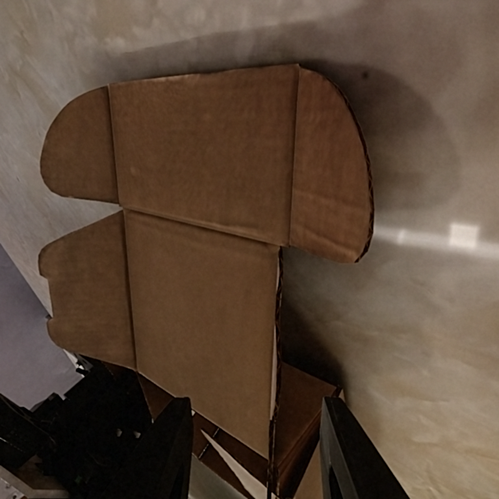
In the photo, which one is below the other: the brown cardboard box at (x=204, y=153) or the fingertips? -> In the photo, the fingertips are below the brown cardboard box at (x=204, y=153).
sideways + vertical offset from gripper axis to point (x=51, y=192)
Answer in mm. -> The alignment correction needed for point (x=51, y=192) in gripper coordinates is 188 millimeters left and 38 millimeters down.
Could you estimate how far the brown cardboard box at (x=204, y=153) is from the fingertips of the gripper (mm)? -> The fingertips are 97 millimeters from the brown cardboard box.
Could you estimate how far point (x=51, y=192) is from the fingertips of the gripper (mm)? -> The fingertips are 317 millimeters from point (x=51, y=192).
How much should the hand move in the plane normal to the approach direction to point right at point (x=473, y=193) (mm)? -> The alignment correction needed for point (x=473, y=193) in the gripper's own frame is 68 millimeters right and 45 millimeters up.
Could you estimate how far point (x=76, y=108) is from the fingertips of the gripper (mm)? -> The fingertips are 164 millimeters from point (x=76, y=108).
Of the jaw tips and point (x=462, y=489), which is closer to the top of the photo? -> The jaw tips are nearer the top of the photo than point (x=462, y=489).
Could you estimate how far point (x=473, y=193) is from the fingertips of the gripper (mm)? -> The fingertips are 94 millimeters from point (x=473, y=193).
